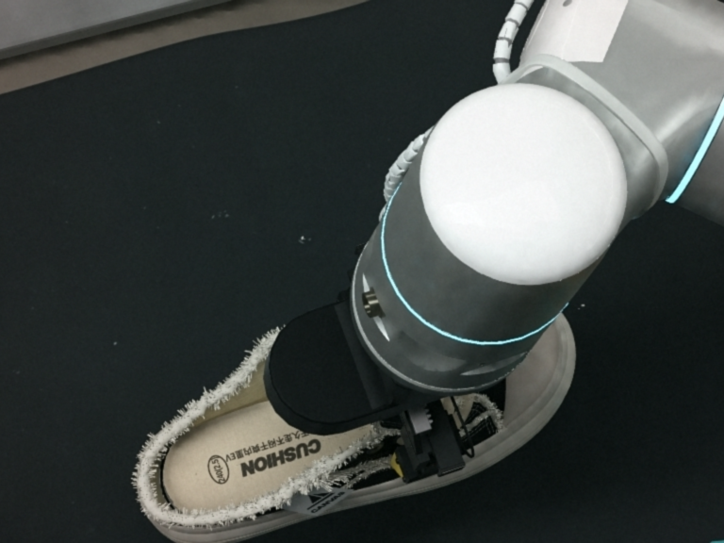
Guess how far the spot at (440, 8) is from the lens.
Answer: about 2.32 m
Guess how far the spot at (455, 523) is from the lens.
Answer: about 2.24 m
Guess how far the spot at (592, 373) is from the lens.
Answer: about 2.26 m
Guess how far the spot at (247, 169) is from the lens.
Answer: about 2.29 m
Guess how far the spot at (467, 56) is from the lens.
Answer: about 2.31 m
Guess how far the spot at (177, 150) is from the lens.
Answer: about 2.29 m
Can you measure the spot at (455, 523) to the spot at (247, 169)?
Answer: about 0.27 m
